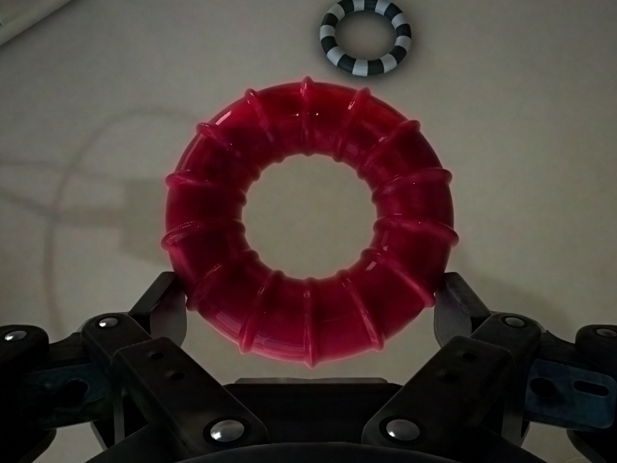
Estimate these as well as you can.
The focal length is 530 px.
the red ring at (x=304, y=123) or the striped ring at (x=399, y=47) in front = red ring
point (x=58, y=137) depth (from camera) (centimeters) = 33.3
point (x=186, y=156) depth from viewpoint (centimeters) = 16.8
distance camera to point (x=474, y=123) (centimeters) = 33.6
